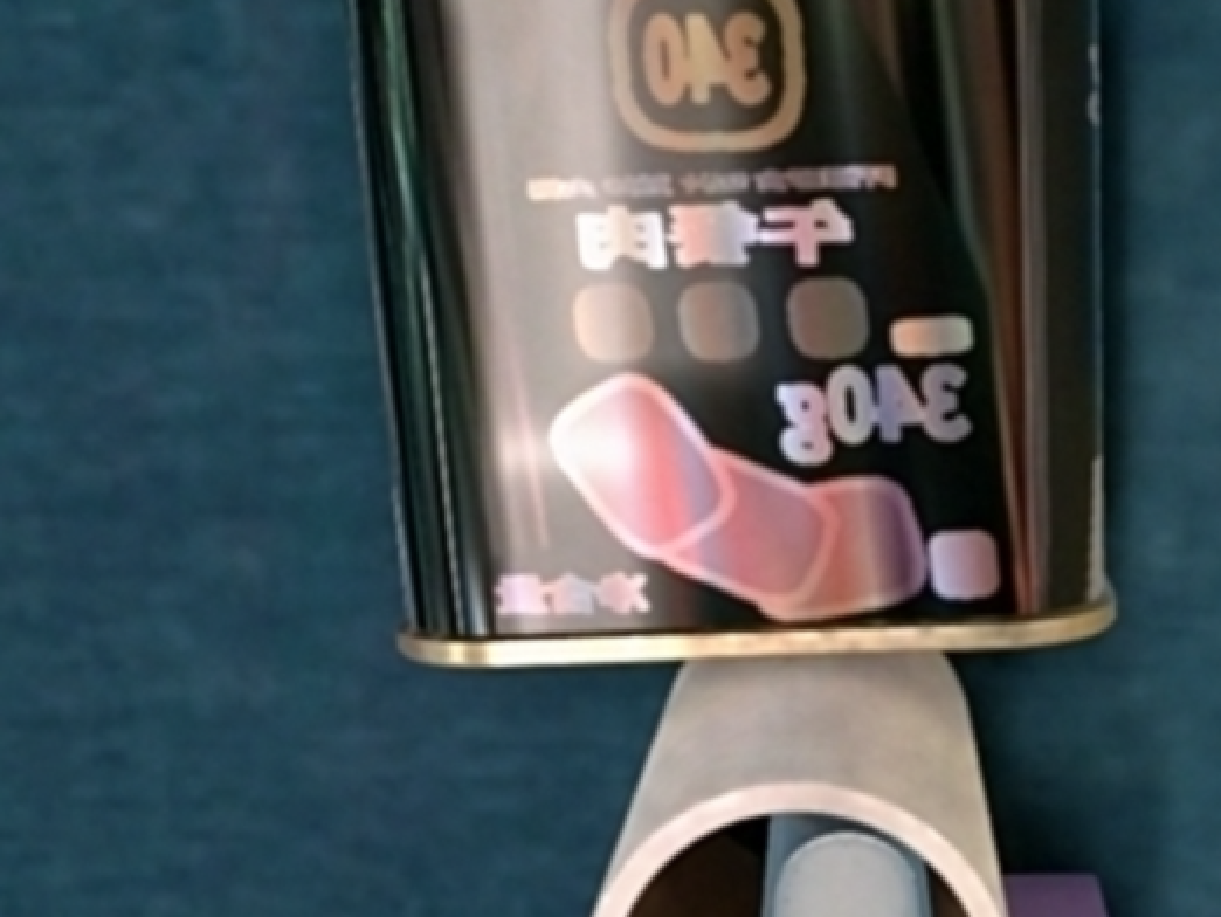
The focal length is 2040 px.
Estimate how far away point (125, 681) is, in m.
0.308
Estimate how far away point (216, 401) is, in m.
0.296
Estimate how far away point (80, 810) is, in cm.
31.4
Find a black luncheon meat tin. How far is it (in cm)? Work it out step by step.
Location: (623, 293)
Opposite edges: (372, 275), (1099, 248)
Apparent span = sqrt((1099 - 372)**2 + (275 - 248)**2) = 728 px
Real span ~ 8.8 cm
Depth = focal length * real span / apparent span = 2040 * 8.8 / 728 = 24.7 cm
